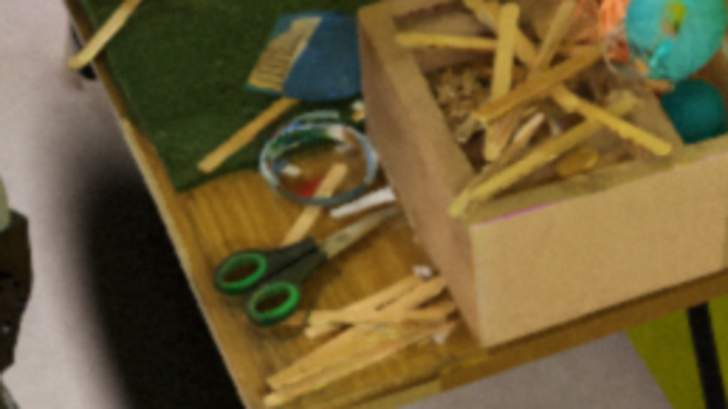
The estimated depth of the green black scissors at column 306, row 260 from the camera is 1.7 m.
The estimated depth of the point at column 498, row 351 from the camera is 1.7 m.
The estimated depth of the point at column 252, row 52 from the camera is 1.9 m.
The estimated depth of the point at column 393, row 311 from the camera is 1.7 m.
